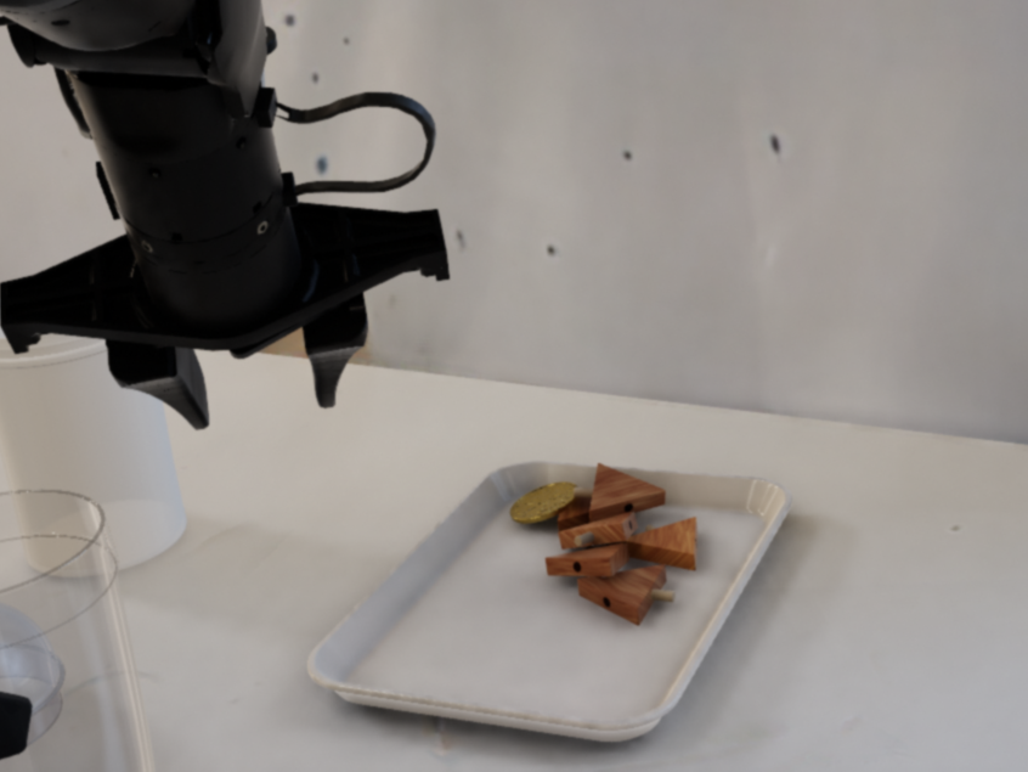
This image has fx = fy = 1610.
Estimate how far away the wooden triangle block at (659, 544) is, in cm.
82.8
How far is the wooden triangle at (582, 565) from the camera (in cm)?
80.5
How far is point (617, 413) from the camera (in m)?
1.00
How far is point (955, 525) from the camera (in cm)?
80.8
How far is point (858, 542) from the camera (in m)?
0.80
